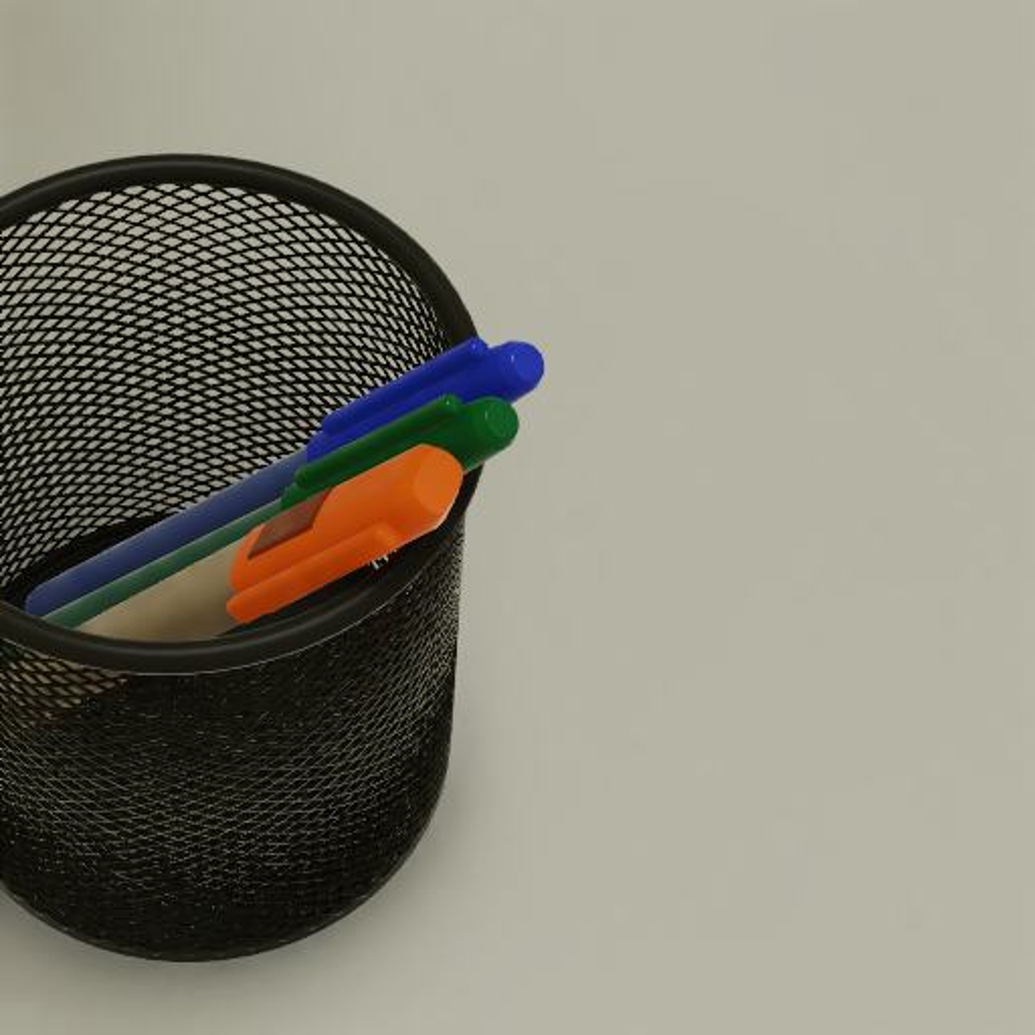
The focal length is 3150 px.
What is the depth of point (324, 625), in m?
0.425
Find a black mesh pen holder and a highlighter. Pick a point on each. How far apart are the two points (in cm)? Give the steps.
Black mesh pen holder: pixel (201, 841), depth ≈ 46.8 cm
Highlighter: pixel (308, 565), depth ≈ 43.2 cm
Difference in the image plane ≈ 4.5 cm
Depth difference = 46.8 − 43.2 = 3.6 cm
Distance = √(difference in the image plane² + depth difference²) = √(4.5² + 3.6²) = 5.8 cm
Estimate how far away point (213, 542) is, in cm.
47.2
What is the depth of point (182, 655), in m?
0.421
